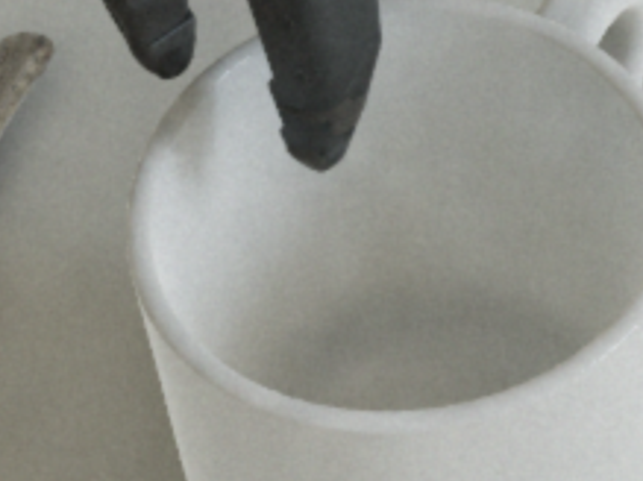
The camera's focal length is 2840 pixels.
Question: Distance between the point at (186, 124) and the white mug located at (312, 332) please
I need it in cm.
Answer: 7.4 cm

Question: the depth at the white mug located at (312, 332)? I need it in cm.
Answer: 51.0 cm

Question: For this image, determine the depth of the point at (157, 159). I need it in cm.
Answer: 44.1 cm

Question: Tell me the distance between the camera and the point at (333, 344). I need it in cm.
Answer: 51.3 cm

